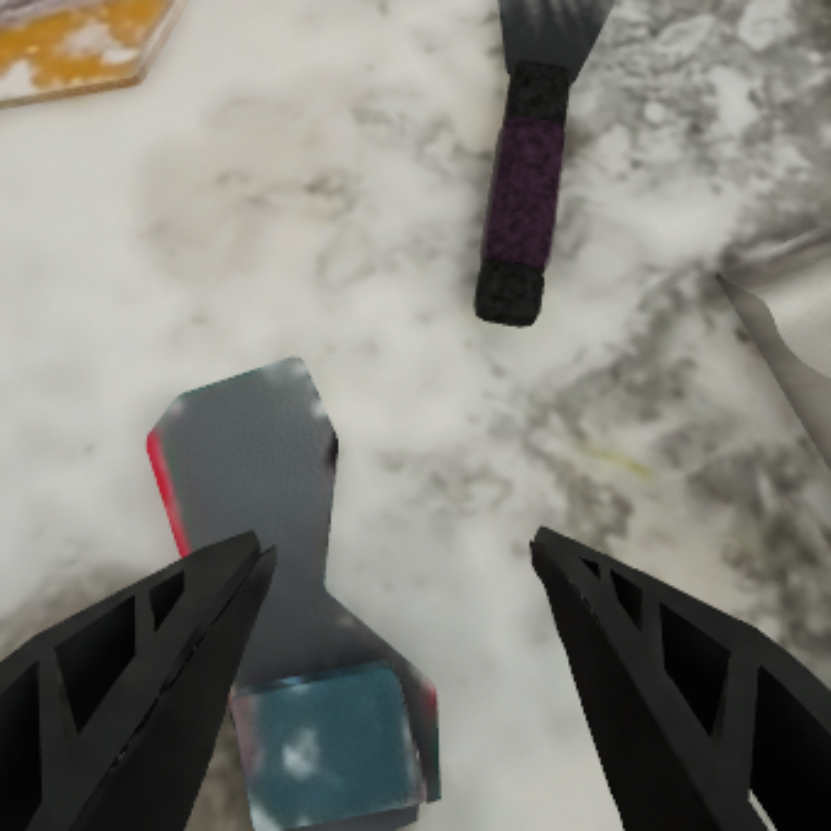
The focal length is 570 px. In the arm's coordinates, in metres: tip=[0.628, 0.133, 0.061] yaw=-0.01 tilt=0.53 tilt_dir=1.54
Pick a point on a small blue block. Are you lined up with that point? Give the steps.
Small blue block: pixel (302, 729)
Where the gripper would land: (401, 529)
Error right in the picture ≈ -0.024 m
Error up in the picture ≈ -0.044 m
Picture right, in the arm's axes = (cos(yaw), sin(yaw)) = (cos(-0.01), sin(-0.01)) = (1.000, -0.010)
Picture up, in the arm's axes = (-sin(yaw), cos(yaw)) = (0.010, 1.000)
Move = error right × picture right + error up × picture up = -0.024 × (1.000, -0.010) + (-0.044) × (0.010, 1.000) = (-0.024, -0.044) m
Target = tip + move = (0.628, 0.133) + (-0.024, -0.044) = (0.604, 0.089) m
Distance to move = √((-0.024)² + (-0.044)²) = 0.050 m
Lined up (within 0.02 m)? 0.050 ≥ 0.02, so no
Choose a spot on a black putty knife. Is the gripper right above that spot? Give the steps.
Black putty knife: pixel (542, 37)
Where the gripper would land: (401, 529)
Error right in the picture ≈ 0.045 m
Error up in the picture ≈ 0.147 m
Picture right, in the arm's axes = (cos(yaw), sin(yaw)) = (cos(-0.01), sin(-0.01)) = (1.000, -0.010)
Picture up, in the arm's axes = (-sin(yaw), cos(yaw)) = (0.010, 1.000)
Move = error right × picture right + error up × picture up = 0.045 × (1.000, -0.010) + 0.147 × (0.010, 1.000) = (0.046, 0.147) m
Target = tip + move = (0.628, 0.133) + (0.046, 0.147) = (0.674, 0.280) m
Distance to move = √(0.046² + 0.147²) = 0.154 m
Lined up (within 0.02 m)? 0.154 ≥ 0.02, so no
